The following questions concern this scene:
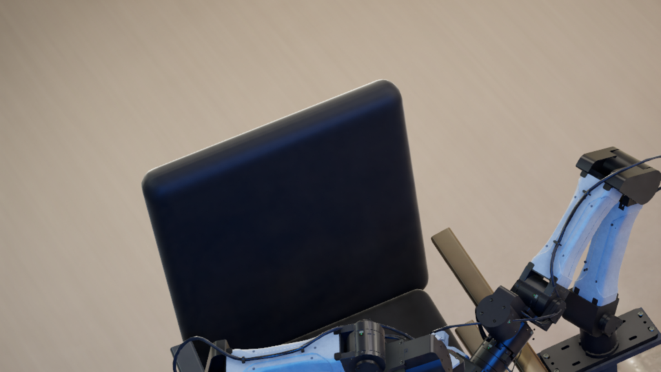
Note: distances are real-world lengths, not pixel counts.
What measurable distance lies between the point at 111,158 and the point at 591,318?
184.8cm

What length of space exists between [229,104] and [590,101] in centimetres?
84.0

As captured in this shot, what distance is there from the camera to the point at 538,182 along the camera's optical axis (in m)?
5.479

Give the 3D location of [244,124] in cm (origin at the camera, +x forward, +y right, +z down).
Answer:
(571.3, -19.9, -14.1)

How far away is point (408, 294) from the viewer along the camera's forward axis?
15.044 feet

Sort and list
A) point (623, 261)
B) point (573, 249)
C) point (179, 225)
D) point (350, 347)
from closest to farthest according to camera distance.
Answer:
point (350, 347) → point (573, 249) → point (179, 225) → point (623, 261)

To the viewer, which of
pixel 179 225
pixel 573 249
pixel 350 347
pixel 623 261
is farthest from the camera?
pixel 623 261

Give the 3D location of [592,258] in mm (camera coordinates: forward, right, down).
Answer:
(4102, 436, 119)

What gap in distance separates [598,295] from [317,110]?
579mm

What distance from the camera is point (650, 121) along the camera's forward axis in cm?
556.1

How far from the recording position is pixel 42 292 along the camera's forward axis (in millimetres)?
5442

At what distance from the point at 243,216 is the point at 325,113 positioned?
0.765 feet

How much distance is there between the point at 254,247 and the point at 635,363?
1104 millimetres

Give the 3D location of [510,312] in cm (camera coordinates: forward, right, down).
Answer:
(390.5, 28.5, 20.0)

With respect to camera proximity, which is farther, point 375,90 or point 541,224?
point 541,224

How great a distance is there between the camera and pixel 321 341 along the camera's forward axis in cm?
374.9

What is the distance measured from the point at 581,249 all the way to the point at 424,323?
60.3 centimetres

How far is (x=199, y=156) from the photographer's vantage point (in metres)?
4.206

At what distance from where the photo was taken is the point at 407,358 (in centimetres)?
374.6

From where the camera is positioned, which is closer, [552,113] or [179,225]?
[179,225]

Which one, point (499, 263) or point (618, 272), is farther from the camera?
point (499, 263)

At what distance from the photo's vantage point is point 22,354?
17.487 ft

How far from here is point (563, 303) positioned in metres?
3.978
